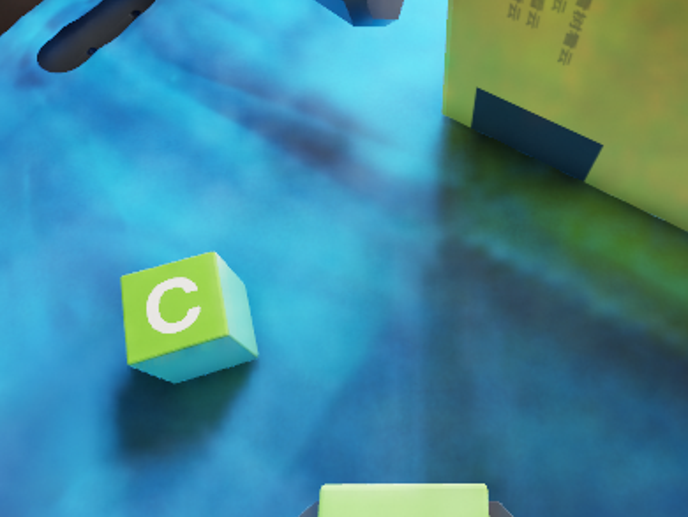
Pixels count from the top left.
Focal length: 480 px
Q: Order the green cube @ column 184, row 322 and point column 394, row 276 by distance to the camera: which is closest?
1. point column 394, row 276 2. the green cube @ column 184, row 322
A: 2
Q: From the viewpoint of this shot, is point column 82, row 110 under 20 centimetres away?
1. Yes 2. No
A: 2
Q: Find the depth of point column 597, row 207.
1. 29.9 centimetres 2. 48.7 centimetres 3. 18.4 centimetres
A: 3
Q: So how far away from us is point column 486, row 389 in this picture?
1. 16.2 centimetres 2. 22.7 centimetres
A: 1
Q: Is point column 454, row 89 at a shallower depth than point column 57, row 184?
1. Yes 2. No
A: 1
Q: What's the depth of point column 18, row 223 in this frame?
1. 10.5 centimetres 2. 2.4 centimetres 3. 22.0 centimetres 4. 5.0 centimetres
A: 3
Q: How far is it from point column 597, row 207 over to the green cube @ column 184, row 322?
1. 15.8 centimetres 2. 10.0 centimetres
A: 1
